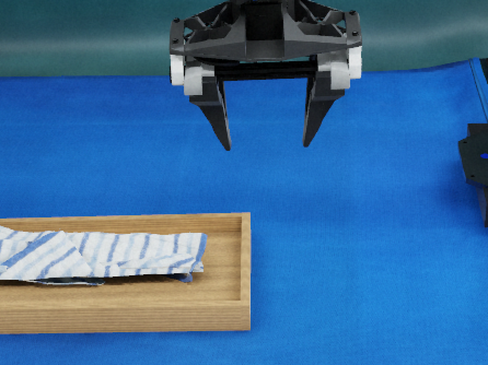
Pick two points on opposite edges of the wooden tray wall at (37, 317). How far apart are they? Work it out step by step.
Actual size ≈ 2.7 cm
Edges: (37, 303), (37, 333)
Apparent size = 333 - 303 = 30 px
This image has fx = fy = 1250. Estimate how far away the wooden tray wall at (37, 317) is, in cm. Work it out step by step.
Distance from the camera = focal length * actual size / apparent size = 1250 * 2.7 / 30 = 112.5 cm
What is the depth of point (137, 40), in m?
1.623
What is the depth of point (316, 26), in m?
0.973
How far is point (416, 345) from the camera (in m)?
1.033
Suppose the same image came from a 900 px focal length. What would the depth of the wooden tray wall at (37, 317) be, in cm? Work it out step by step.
Distance from the camera = focal length * actual size / apparent size = 900 * 2.7 / 30 = 81.0 cm
